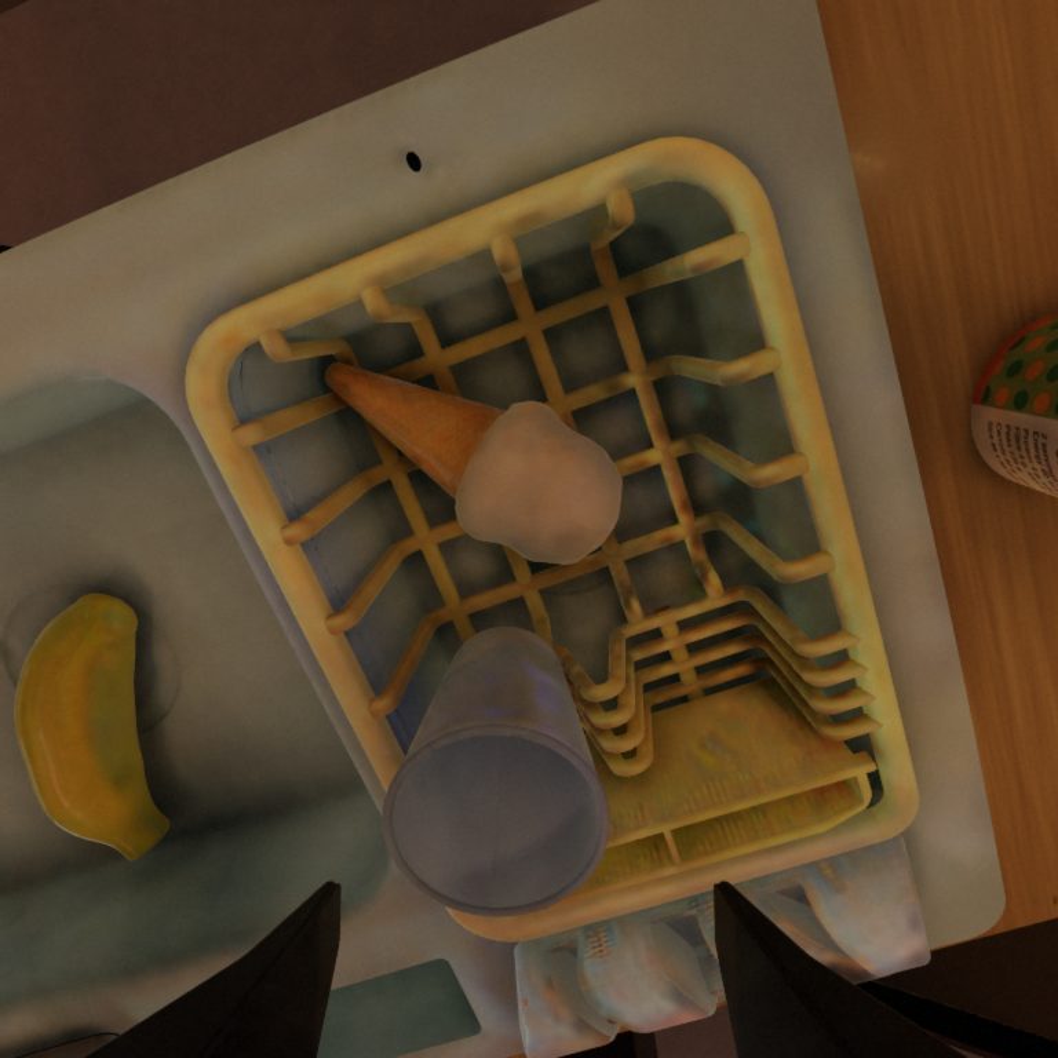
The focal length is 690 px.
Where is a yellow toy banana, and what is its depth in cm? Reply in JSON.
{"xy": [73, 650], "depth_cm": 22.0}
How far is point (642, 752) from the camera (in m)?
0.20
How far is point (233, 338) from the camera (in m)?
0.15
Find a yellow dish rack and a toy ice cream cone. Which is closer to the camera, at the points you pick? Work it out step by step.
Yellow dish rack: at (677, 766), depth ≈ 19.9 cm
Toy ice cream cone: at (500, 460), depth ≈ 17.2 cm
Depths: 17.2 < 19.9
Closer: toy ice cream cone
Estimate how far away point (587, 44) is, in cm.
13.9
